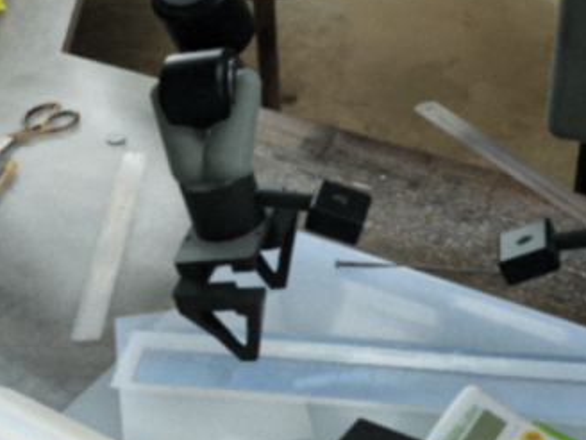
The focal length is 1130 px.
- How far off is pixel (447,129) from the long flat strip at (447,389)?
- Roughly 41.6 cm in a straight line.
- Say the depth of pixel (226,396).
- Roughly 90.3 cm.
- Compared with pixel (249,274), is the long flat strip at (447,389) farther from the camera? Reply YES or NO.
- NO.
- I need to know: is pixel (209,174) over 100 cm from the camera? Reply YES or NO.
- NO.
